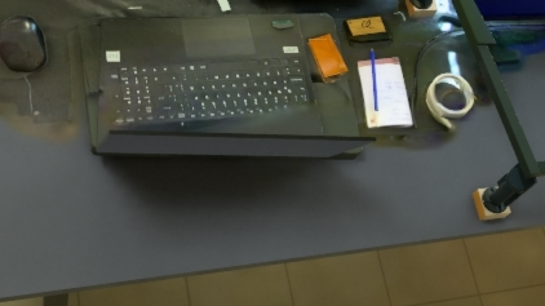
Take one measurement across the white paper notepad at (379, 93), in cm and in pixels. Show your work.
Real size ≈ 9.2 cm
Endpoints: (360, 96), (406, 91)
Apparent size = sqrt((406 - 360)^2 + (96 - 91)^2) = 46 px
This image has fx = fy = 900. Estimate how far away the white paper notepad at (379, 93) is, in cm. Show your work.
Distance = focal length * real size / apparent size = 900 * 9.2 / 46 = 180.0 cm
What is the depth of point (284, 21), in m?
1.661
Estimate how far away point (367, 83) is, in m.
1.695
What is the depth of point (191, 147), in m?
1.406
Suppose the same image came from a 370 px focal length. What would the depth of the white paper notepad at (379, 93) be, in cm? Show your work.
Distance = focal length * real size / apparent size = 370 * 9.2 / 46 = 74.0 cm
